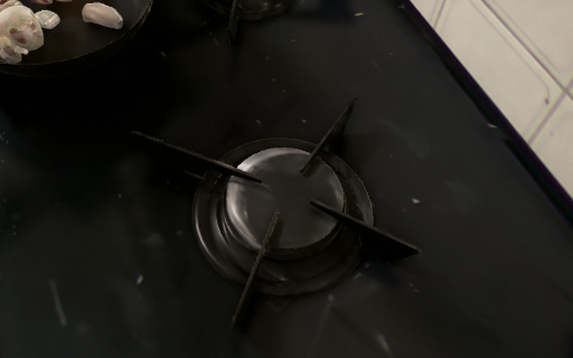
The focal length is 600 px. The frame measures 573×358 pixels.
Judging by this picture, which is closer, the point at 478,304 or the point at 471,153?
the point at 478,304

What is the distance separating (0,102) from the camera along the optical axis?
1.656 ft

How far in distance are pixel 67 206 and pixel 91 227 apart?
2.8 centimetres

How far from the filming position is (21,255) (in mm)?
441

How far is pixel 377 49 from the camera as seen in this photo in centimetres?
58.2

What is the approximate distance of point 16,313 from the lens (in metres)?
0.418

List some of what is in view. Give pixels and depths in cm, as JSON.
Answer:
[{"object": "pan support", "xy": [169, 151], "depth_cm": 46.5}, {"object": "garlic clove", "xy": [110, 13], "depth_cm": 50.5}, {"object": "stove burner", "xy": [272, 252], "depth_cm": 43.4}]

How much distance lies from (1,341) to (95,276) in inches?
2.89

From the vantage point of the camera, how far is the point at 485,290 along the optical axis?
453 mm

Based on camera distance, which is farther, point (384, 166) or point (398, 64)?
point (398, 64)

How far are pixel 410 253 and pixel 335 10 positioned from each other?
28.7 cm

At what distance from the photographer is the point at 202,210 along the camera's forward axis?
467mm

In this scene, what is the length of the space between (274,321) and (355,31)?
1.010 feet

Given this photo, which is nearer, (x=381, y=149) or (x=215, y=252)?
(x=215, y=252)

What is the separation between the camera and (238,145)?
508mm

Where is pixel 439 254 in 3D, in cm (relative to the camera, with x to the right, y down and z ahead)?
(11.9, 5.9, 46.6)

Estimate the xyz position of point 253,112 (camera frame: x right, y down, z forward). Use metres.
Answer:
(-0.029, -0.059, 0.529)

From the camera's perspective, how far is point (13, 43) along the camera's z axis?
1.535 ft
